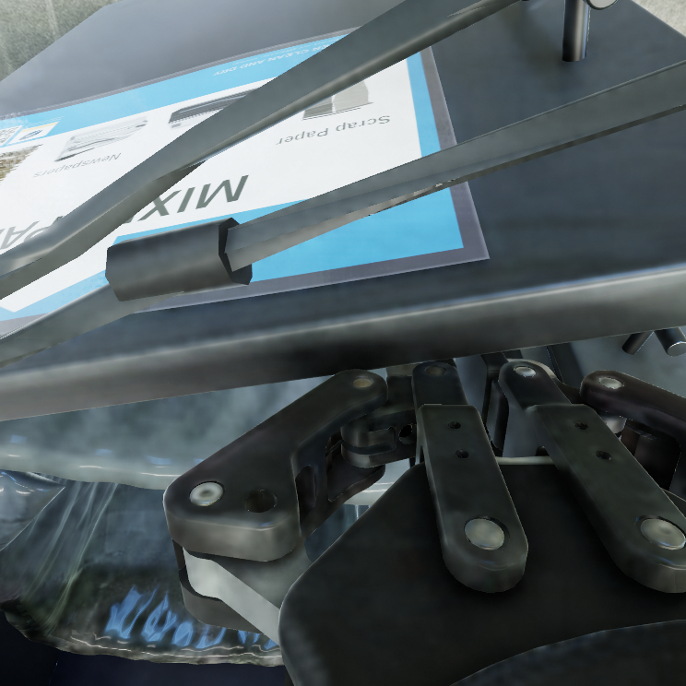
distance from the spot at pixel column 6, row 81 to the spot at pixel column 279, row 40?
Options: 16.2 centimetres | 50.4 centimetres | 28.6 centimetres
28.6 centimetres
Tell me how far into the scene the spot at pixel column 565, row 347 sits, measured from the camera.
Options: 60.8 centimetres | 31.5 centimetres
31.5 centimetres
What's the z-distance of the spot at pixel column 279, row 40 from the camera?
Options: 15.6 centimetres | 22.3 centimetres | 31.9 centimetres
31.9 centimetres
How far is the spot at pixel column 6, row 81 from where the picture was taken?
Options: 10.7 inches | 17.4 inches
17.4 inches
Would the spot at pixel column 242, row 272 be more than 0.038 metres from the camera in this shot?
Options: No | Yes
Yes
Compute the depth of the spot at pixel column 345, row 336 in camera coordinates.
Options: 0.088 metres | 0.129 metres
0.129 metres
